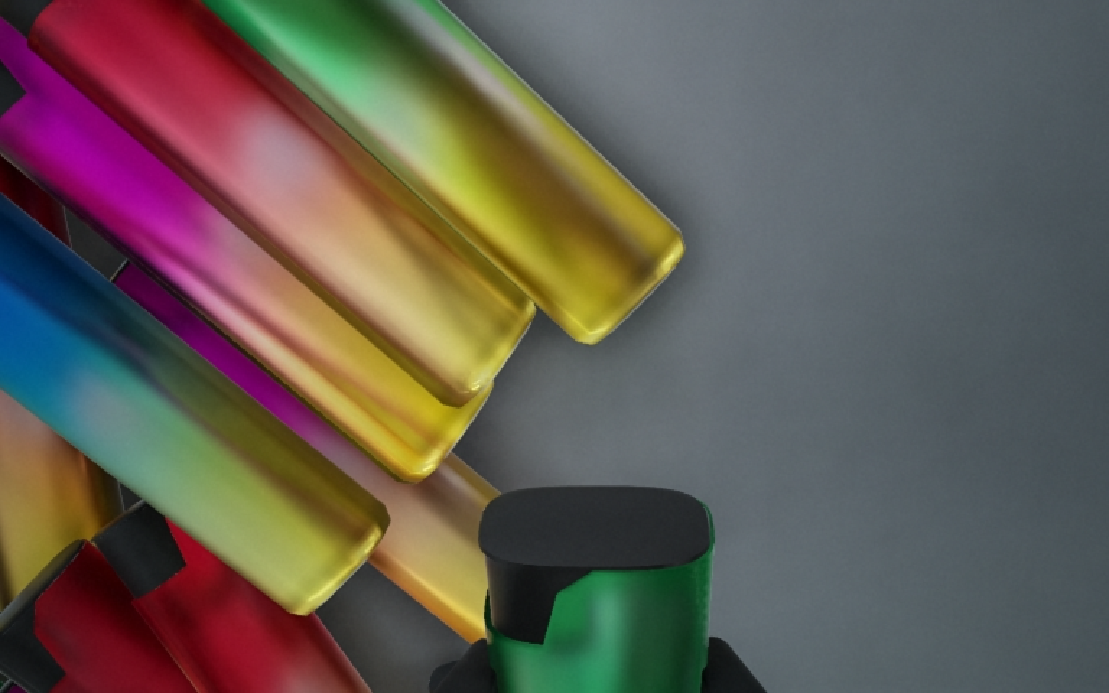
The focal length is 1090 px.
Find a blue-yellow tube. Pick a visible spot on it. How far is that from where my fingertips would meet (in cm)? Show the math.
Where the fingertips would meet: pixel (599, 684), depth ≈ 11.5 cm
Blue-yellow tube: pixel (225, 441), depth ≈ 14.5 cm
Ahead = object depth − fingertip depth = 14.5 − 11.5 = 3.0 cm
Right of the fingertips ≈ -4.9 cm
Down from the fingertips ≈ -2.3 cm
Distance = √(ahead² + right² + down²) = √(3.0² + (-4.9)² + (-2.3)²) = 6.2 cm
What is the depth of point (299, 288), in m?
0.144
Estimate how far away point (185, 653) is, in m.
0.152
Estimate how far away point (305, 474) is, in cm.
14.7
